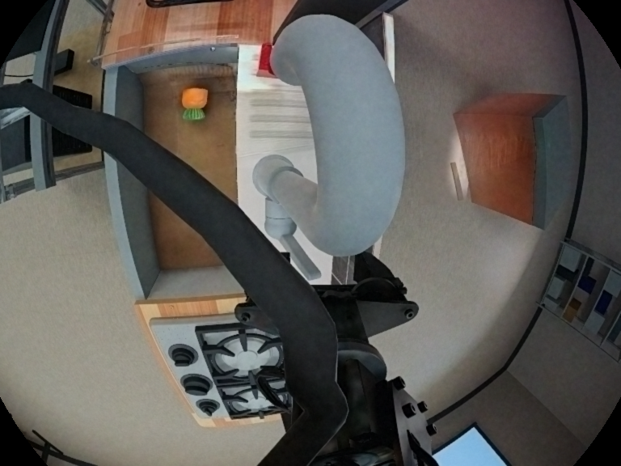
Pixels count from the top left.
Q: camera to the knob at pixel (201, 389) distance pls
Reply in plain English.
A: Somewhere near 12.4 inches.
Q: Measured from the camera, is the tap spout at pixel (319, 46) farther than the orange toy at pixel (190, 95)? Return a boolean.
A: False
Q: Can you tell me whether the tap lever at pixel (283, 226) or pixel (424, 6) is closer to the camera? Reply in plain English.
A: The nearer one is the tap lever at pixel (283, 226).
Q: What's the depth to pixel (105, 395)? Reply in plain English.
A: I'd estimate 34.4 inches.
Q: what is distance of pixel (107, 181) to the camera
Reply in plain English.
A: Roughly 8.5 inches.
